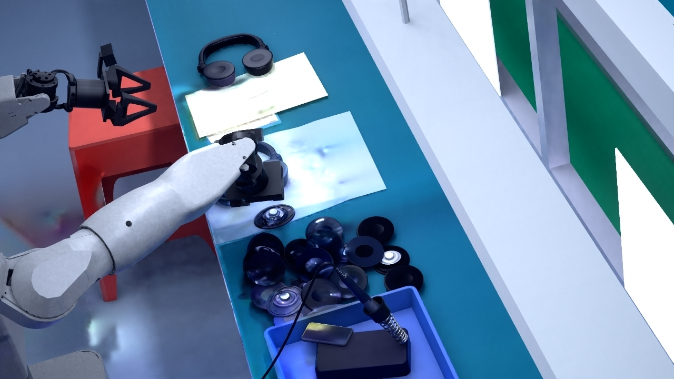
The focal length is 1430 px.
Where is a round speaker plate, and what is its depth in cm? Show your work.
Location: (283, 212)
Endpoints: (253, 223), (294, 210)
Apparent size = √((294 - 253)² + (223 - 210)²) = 43 px
Real size ≈ 8.2 cm
Depth = focal length × real size / apparent size = 1430 × 8.2 / 43 = 272.7 cm
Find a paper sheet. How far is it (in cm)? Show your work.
Location: (221, 109)
Endpoints: (192, 116), (315, 73)
Apparent size = √((315 - 192)² + (116 - 73)²) = 130 px
Real size ≈ 28.2 cm
Depth = focal length × real size / apparent size = 1430 × 28.2 / 130 = 310.2 cm
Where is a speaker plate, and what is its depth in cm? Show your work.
Location: (370, 256)
Endpoints: (345, 251), (383, 251)
Apparent size = 383 - 345 = 38 px
Real size ≈ 6.9 cm
Depth = focal length × real size / apparent size = 1430 × 6.9 / 38 = 259.7 cm
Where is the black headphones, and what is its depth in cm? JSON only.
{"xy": [222, 75], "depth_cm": 310.7}
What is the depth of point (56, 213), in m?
4.04
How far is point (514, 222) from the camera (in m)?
1.23
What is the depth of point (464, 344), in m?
2.35
